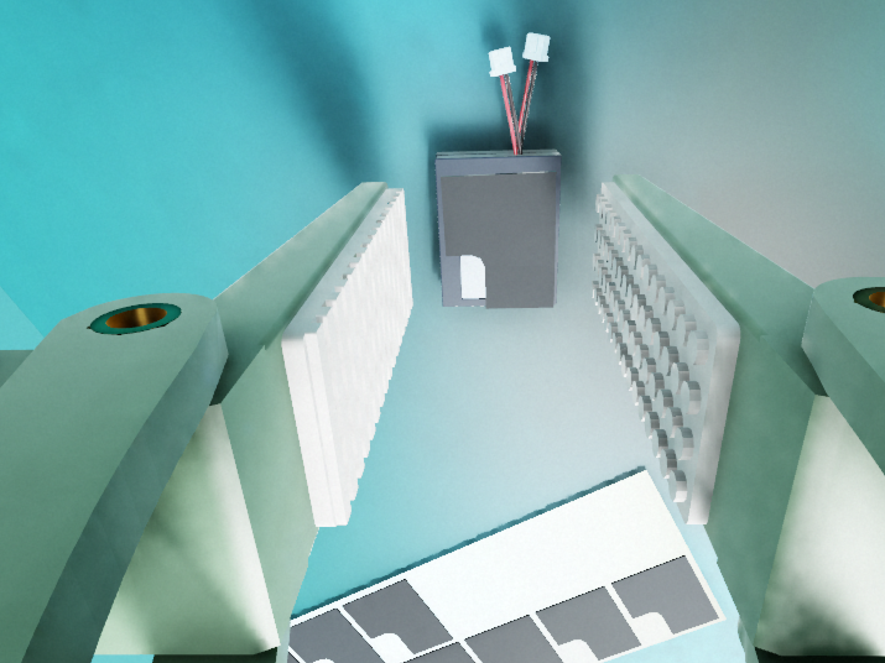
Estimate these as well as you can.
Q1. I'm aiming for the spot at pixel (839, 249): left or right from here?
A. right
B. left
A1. A

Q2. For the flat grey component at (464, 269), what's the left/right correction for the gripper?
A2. Left: 0.007 m.

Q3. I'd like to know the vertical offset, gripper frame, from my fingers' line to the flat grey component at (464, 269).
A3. Down: 0.009 m.

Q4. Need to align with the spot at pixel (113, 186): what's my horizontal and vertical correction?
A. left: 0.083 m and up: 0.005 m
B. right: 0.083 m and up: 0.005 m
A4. A

